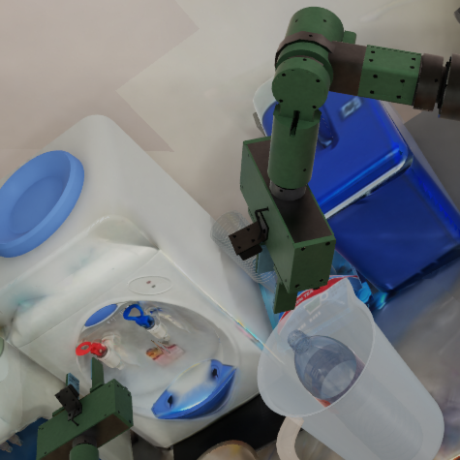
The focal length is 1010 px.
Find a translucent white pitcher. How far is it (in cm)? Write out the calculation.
Position in the image: (393, 446)
Edge pixels: (277, 447), (401, 358)
Size in the image = sqrt((401 - 277)^2 + (447 - 358)^2) = 153 px
Physical size: about 22.8 cm
Distance from the camera = focal length * physical size / size in the image = 1010 * 22.8 / 153 = 150.5 cm
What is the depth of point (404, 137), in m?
1.69
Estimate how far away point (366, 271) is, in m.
1.76
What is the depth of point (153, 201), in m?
1.72
